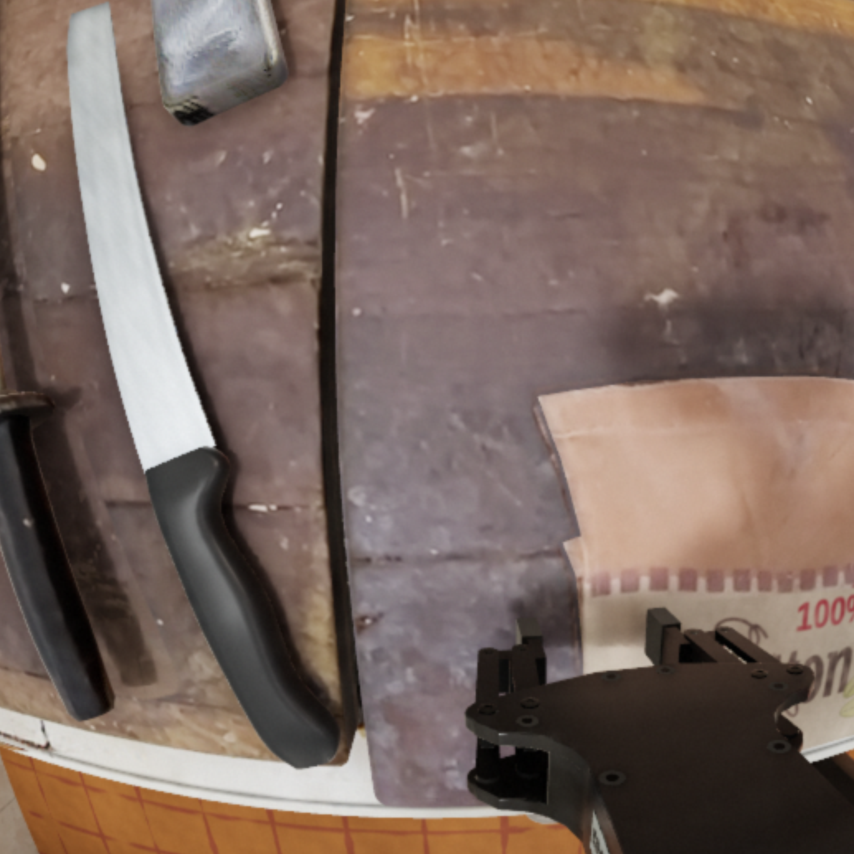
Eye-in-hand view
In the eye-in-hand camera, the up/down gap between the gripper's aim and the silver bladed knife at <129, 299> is 12.2 cm up.
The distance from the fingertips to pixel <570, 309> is 11.8 cm.
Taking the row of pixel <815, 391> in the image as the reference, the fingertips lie below it.
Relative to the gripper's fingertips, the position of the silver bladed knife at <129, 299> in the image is higher.
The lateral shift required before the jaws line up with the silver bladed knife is 17.5 cm left.
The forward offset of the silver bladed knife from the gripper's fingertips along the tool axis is 1.0 cm.
